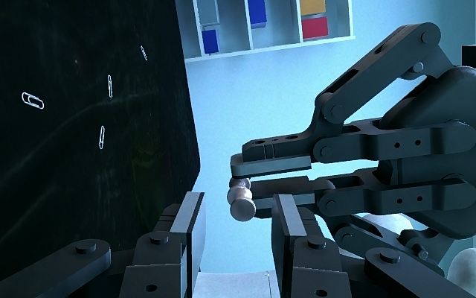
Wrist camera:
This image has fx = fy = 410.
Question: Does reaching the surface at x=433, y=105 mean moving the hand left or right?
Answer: right

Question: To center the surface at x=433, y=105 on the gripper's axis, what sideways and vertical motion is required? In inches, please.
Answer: 3.4 to the right, 1.5 up

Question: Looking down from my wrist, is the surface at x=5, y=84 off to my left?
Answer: yes

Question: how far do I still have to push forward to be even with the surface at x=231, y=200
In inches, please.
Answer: 1.1

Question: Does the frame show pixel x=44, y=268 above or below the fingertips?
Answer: below

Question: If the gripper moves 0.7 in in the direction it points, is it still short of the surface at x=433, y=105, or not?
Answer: yes

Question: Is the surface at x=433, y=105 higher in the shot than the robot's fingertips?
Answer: yes

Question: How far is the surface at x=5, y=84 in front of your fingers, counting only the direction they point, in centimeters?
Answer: 12.3

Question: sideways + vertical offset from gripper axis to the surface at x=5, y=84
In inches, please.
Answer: 6.0 to the left, 1.5 up

